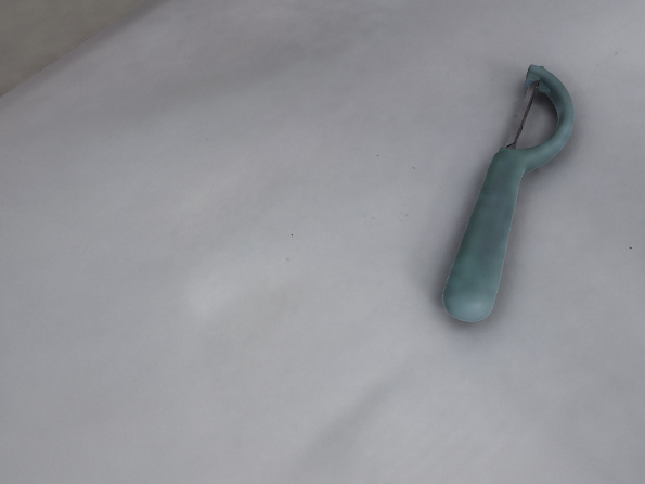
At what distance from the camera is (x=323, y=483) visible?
318 mm

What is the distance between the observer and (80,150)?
483 millimetres

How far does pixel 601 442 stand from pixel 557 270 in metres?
0.085

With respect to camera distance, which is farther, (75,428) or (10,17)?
(10,17)

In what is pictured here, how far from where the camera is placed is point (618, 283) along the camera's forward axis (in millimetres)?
336

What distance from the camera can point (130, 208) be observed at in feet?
1.447

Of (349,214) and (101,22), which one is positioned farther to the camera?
(101,22)

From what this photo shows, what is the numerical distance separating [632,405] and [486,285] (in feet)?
0.263

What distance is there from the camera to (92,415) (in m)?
0.367

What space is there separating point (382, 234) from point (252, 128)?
12.4 centimetres

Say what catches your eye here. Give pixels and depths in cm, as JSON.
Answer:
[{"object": "green peeler", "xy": [473, 304], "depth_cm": 32.8}]

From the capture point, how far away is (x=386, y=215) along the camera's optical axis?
0.391 meters

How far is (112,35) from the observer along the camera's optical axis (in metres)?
0.548

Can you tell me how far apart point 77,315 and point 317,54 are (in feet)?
0.744

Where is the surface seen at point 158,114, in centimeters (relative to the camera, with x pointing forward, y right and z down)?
(48.4, -11.1, -8.6)

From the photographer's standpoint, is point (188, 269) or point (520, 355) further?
point (188, 269)

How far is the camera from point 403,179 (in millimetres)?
402

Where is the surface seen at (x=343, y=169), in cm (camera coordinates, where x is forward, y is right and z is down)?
(41.6, 1.2, -4.2)
